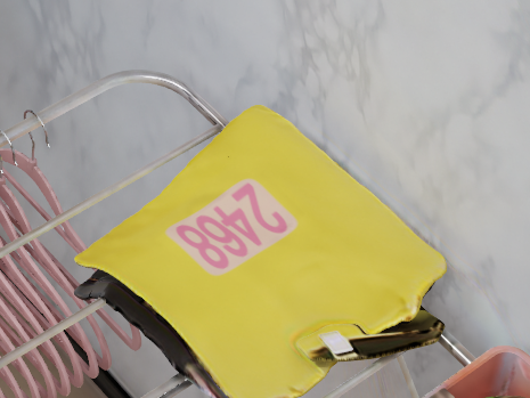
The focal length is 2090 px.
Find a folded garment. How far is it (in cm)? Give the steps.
Location: (397, 341)
Opposite edges: (300, 350), (445, 326)
Size in pixels = sqrt((445 - 300)^2 + (350 - 326)^2) = 147 px
Physical size ≈ 15.6 cm
Distance = focal length * physical size / size in pixels = 2090 * 15.6 / 147 = 221.8 cm
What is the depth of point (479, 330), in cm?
226.8
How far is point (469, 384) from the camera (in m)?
2.042
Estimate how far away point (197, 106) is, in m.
2.333
